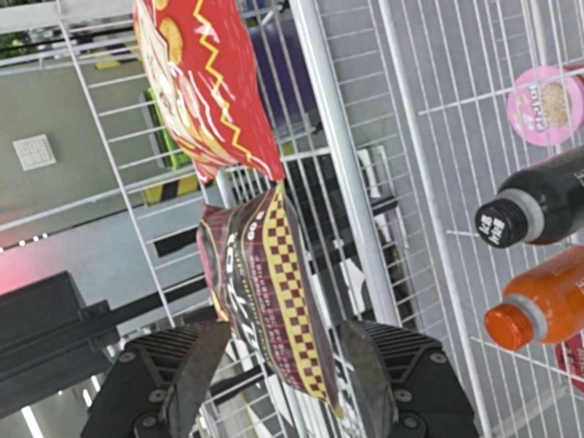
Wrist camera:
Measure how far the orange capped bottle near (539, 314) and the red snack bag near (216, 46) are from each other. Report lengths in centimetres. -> approximately 32.3 centimetres
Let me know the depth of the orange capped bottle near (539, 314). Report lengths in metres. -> approximately 0.355 metres
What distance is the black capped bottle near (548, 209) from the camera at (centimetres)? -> approximately 32.2 centimetres
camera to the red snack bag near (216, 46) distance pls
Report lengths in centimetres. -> approximately 22.8 centimetres
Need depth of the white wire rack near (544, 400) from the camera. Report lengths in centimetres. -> approximately 68.2 centimetres
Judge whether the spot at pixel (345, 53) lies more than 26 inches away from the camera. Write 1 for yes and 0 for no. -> 1
